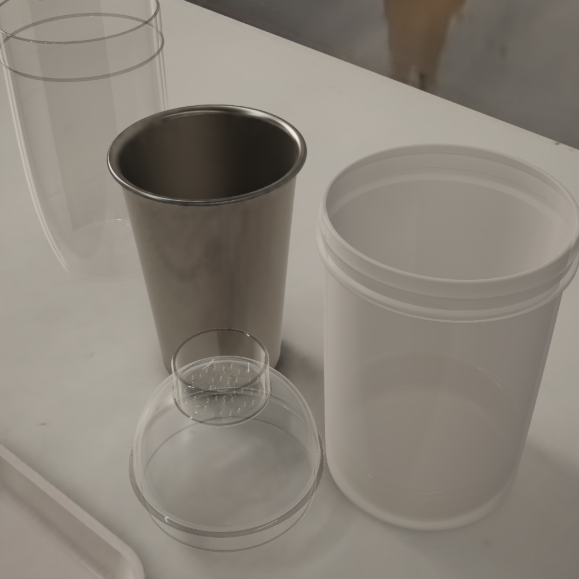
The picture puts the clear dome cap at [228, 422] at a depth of 0.375 meters.
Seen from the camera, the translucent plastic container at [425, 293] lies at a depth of 0.315 meters.
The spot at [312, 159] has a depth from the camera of 0.659 meters.
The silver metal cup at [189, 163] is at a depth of 0.462 meters.
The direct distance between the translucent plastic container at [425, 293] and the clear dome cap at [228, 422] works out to 0.106 meters.
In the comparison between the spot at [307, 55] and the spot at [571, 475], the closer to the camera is the spot at [571, 475].
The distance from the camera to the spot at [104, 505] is 0.415 meters.
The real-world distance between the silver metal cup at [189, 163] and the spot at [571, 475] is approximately 0.237 meters.
